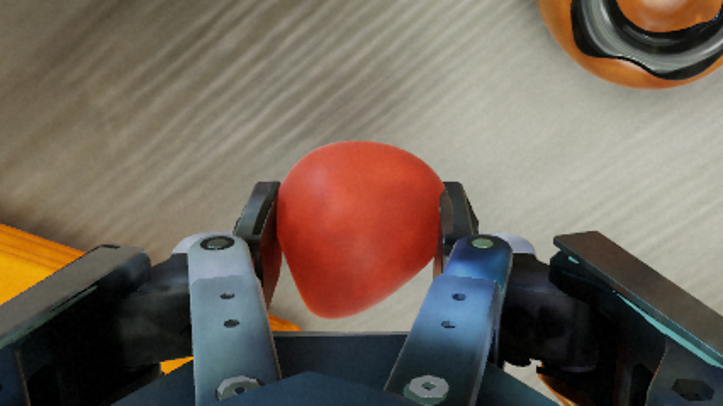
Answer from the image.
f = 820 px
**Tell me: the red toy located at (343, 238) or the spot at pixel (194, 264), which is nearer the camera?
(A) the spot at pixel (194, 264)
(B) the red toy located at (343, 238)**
A

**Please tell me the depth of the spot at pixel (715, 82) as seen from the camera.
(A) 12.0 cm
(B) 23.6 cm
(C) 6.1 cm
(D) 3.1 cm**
B

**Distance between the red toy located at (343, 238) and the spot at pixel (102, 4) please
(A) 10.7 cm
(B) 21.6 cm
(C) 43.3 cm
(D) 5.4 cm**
A

